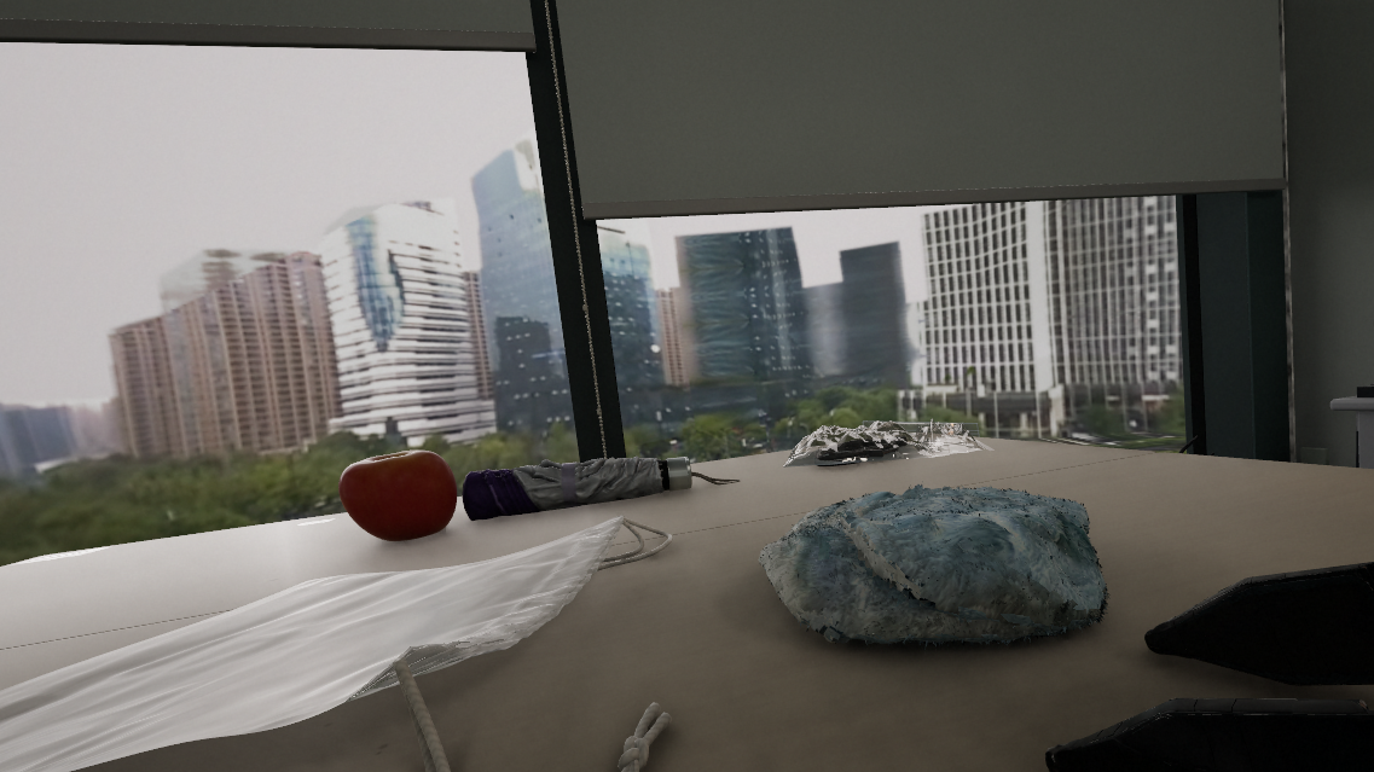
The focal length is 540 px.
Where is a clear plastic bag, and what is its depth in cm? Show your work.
Position in the image: (931, 442)
Edges: (794, 449), (970, 433)
Span in the image = sqrt((970 - 794)^2 + (449 - 433)^2) = 177 px
Real span ≈ 21.1 cm
Distance = focal length * real span / span in the image = 540 * 21.1 / 177 = 64.4 cm
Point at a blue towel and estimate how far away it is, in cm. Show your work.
Position in the image: (864, 564)
Edges: (766, 571), (1098, 560)
Span in the image = sqrt((1098 - 766)^2 + (571 - 560)^2) = 332 px
Real span ≈ 13.0 cm
Distance = focal length * real span / span in the image = 540 * 13.0 / 332 = 21.1 cm
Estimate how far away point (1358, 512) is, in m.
0.29
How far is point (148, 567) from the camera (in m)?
0.50
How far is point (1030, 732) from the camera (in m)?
0.15
